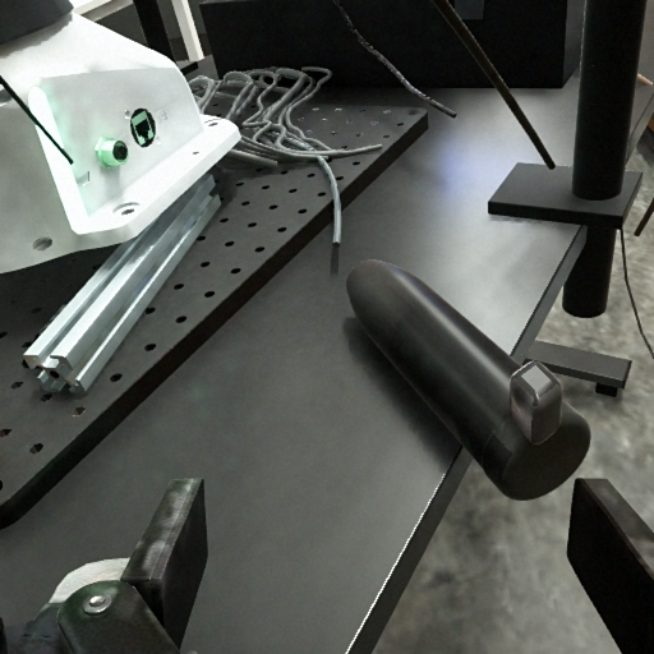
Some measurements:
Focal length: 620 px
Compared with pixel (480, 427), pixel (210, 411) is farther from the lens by 8 cm.
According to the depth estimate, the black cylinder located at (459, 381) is 24 cm from the camera.
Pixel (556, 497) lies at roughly 114 cm from the camera.
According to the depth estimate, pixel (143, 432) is 30 cm from the camera.
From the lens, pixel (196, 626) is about 22 cm away.
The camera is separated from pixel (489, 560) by 107 cm.
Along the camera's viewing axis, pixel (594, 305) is 43 cm out.
